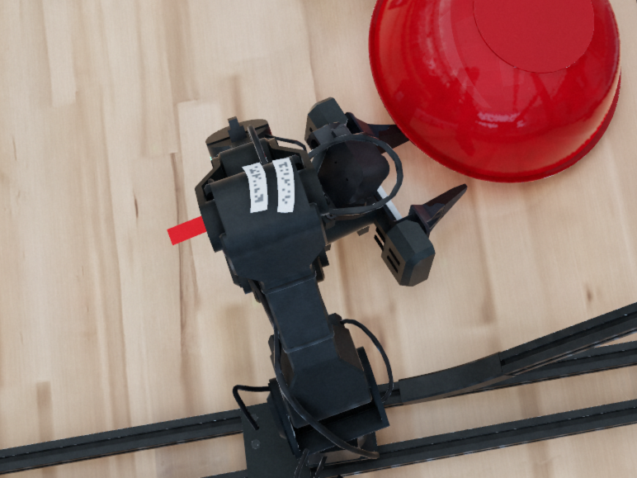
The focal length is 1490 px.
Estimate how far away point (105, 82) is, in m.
1.477
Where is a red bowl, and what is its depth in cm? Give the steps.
Location: (545, 47)
Edges: (368, 57), (621, 57)
Size in pixels = 621 - 368 = 253 px
True size ≈ 23.7 cm
Depth = focal length · true size / size in pixels = 1490 · 23.7 / 253 = 139.6 cm
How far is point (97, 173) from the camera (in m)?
1.447
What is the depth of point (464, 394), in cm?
137.6
